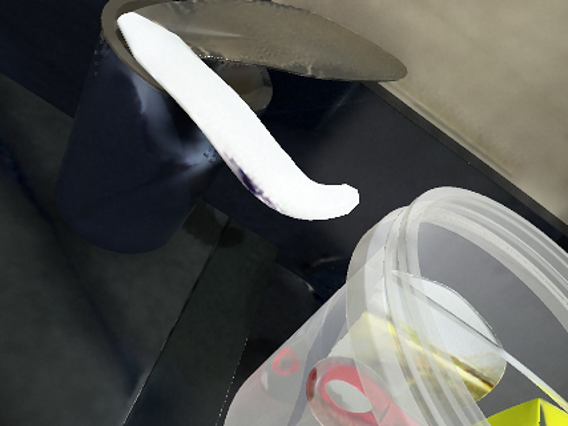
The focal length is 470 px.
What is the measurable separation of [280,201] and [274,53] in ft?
0.34

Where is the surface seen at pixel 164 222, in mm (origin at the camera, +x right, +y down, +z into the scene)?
(-78, 6, 307)

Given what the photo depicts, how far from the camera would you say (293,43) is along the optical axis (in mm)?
266

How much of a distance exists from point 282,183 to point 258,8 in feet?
0.41

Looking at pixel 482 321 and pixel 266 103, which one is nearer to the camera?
pixel 266 103

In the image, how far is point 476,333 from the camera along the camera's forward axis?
0.24 m

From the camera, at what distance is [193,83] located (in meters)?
0.21

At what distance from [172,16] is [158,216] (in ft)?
0.39

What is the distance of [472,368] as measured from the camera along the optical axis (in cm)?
31.4

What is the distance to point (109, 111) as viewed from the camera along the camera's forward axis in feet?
0.81

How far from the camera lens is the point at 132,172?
0.868 feet

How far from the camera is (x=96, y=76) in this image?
24.7cm

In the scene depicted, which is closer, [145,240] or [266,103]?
[266,103]

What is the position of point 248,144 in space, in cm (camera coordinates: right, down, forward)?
(-1.6, -3.0, 20.5)

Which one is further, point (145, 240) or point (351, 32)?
point (145, 240)

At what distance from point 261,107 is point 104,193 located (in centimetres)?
10.7

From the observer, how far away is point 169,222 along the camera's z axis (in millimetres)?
311

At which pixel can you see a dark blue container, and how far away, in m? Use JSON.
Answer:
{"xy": [141, 173], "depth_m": 0.265}

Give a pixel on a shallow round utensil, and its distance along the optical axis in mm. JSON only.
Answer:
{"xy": [254, 37], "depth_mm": 260}
